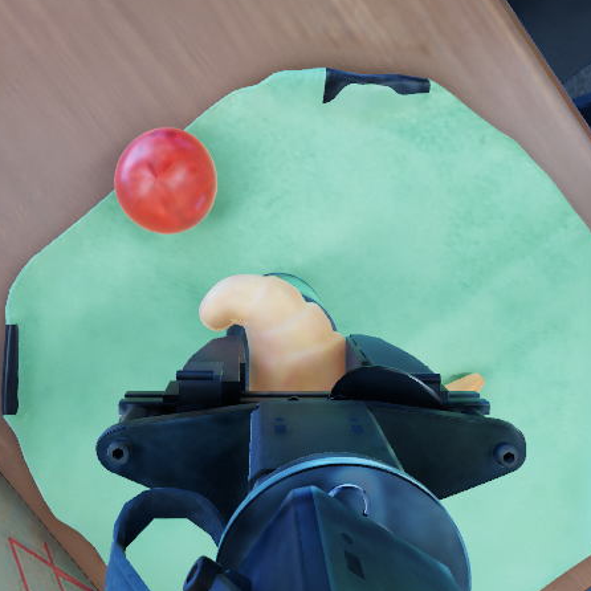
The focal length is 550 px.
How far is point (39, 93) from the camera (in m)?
0.26
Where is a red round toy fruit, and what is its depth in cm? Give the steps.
Pixel: (176, 184)
Endpoints: (165, 127), (165, 234)
Span in pixels = 234 - 127 = 107 px
Real span ≈ 4.5 cm
Depth = focal length · real span / span in pixels = 550 · 4.5 / 107 = 23.1 cm
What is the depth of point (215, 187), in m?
0.24
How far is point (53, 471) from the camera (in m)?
0.28
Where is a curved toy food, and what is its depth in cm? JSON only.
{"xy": [301, 354], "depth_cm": 17.8}
